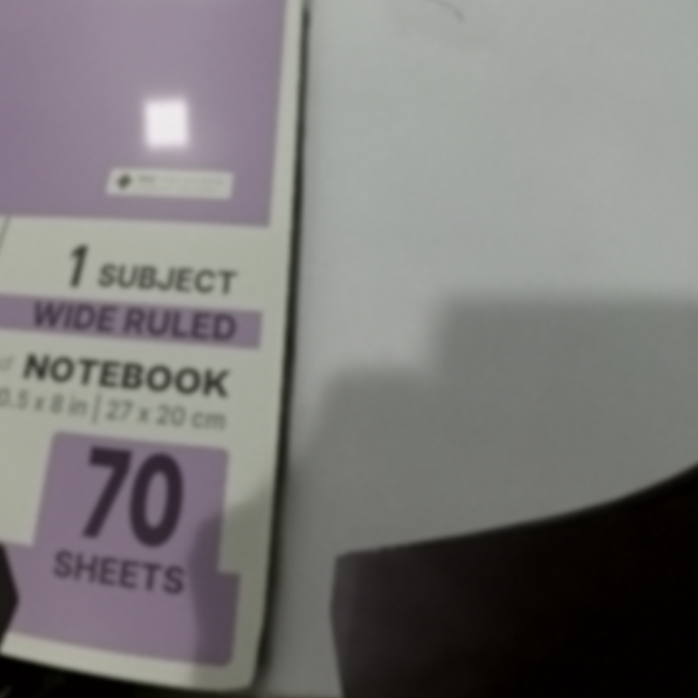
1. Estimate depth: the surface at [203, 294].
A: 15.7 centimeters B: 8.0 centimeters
A
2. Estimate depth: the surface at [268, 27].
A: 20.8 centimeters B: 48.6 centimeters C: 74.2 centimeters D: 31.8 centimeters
A
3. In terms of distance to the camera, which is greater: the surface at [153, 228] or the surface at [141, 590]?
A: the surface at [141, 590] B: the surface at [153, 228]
B
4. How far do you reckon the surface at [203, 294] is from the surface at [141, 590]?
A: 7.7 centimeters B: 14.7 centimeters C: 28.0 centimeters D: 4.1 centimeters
A
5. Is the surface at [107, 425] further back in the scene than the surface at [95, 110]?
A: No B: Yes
A
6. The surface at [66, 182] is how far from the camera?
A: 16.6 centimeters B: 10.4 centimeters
A
